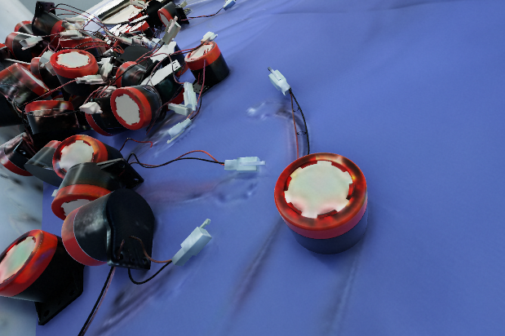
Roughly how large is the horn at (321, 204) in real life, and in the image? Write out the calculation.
True span ≈ 6.2 cm
Edge pixels: (321, 152), (321, 253)
Span in pixels = 253 − 152 = 101 px
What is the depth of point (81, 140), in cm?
25.1
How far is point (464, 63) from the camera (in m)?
0.20
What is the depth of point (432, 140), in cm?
16.6
